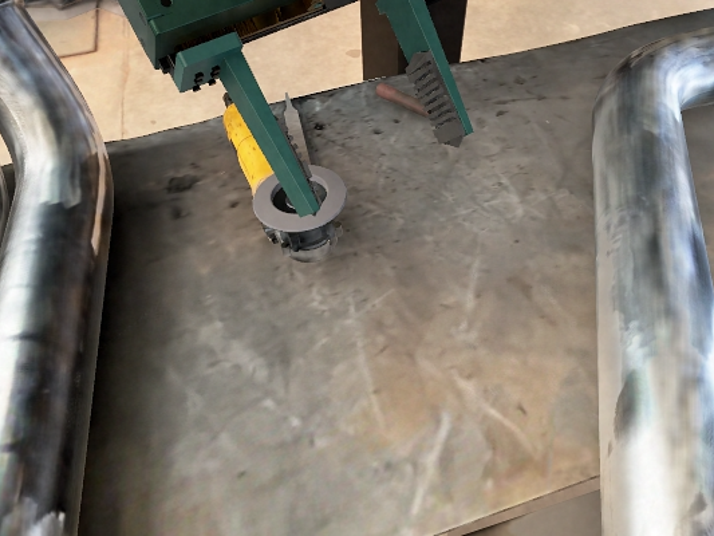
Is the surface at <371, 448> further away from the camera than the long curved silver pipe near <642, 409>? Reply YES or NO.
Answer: YES
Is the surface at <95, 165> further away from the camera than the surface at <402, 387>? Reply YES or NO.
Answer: YES
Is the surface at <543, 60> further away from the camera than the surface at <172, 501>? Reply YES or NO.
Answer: YES
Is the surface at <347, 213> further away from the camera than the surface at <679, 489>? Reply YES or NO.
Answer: YES
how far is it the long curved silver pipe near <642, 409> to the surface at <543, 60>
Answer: ~23.9 in
